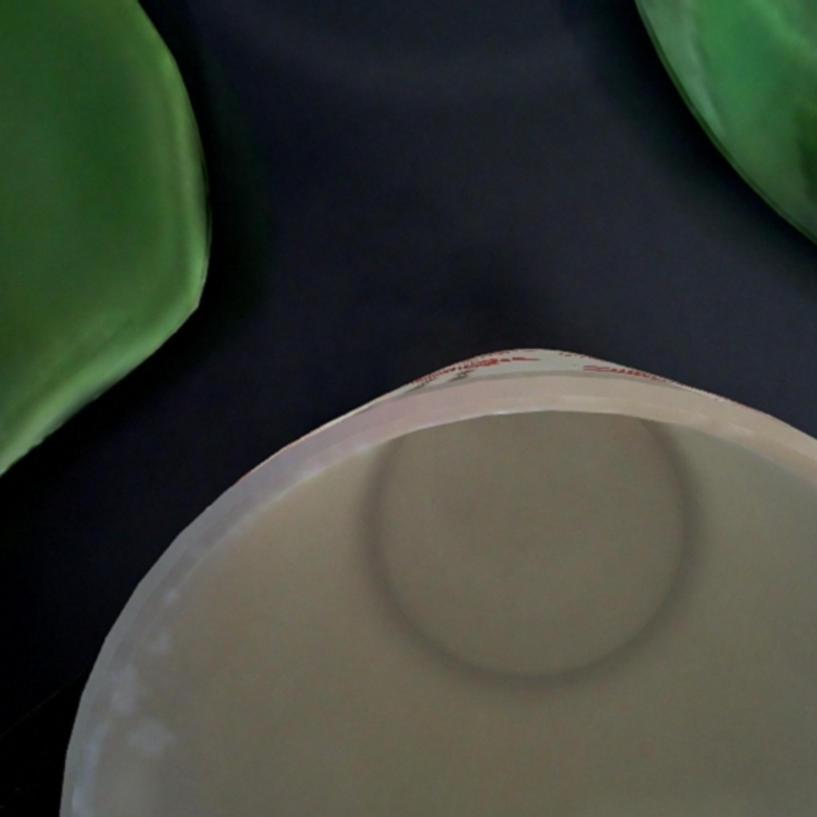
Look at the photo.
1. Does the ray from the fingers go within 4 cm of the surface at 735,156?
No.
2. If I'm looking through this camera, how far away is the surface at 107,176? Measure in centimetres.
14.0 cm.
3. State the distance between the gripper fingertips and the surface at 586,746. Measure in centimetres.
4.7 cm.
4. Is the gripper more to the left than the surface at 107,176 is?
No.
